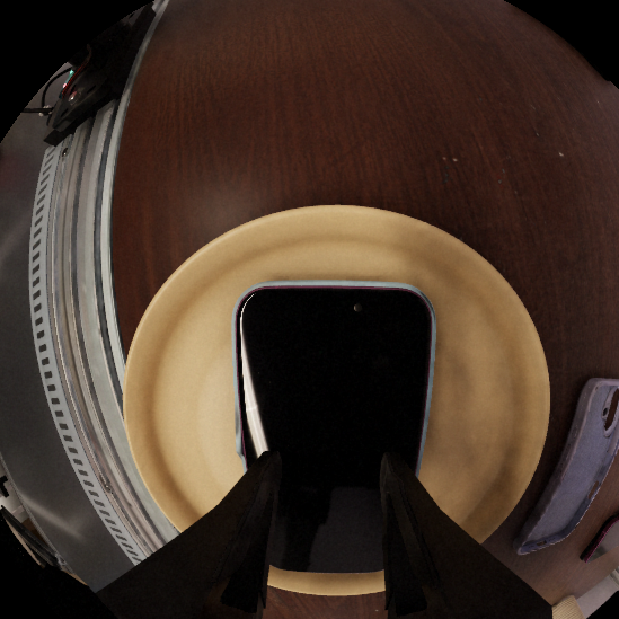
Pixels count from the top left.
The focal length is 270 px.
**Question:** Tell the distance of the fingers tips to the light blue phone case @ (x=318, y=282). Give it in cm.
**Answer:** 6.7 cm

